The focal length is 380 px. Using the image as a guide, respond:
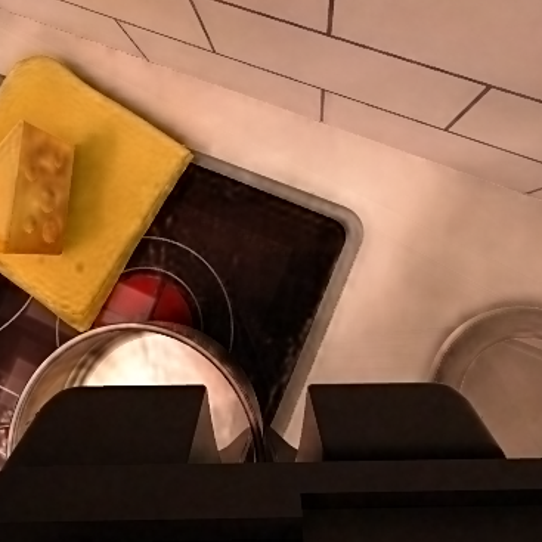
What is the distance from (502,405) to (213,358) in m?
0.196

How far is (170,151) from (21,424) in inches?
5.04

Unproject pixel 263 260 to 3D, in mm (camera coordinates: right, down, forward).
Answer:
(-4, -7, 183)

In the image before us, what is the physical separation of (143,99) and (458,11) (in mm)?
158

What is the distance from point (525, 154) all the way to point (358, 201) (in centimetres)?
6.8

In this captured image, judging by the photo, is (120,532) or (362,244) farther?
(362,244)

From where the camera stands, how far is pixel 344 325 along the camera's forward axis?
18.5 centimetres

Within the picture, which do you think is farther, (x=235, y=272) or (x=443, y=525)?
(x=235, y=272)

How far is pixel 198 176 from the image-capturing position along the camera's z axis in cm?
18.4

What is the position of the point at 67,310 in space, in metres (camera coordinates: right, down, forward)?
(-0.100, 0.017, 0.185)

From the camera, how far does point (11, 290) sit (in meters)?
0.195

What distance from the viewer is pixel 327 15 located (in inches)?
3.98

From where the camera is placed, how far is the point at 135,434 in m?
0.043

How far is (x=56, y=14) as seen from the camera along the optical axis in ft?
0.569

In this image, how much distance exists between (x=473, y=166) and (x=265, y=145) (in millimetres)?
96

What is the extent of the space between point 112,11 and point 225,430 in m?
0.184

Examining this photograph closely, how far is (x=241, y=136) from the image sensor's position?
7.32 inches

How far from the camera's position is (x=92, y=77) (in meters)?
0.192

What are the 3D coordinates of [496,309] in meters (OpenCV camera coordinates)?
(0.102, 0.015, 0.178)

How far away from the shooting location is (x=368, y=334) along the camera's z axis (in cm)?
18.4
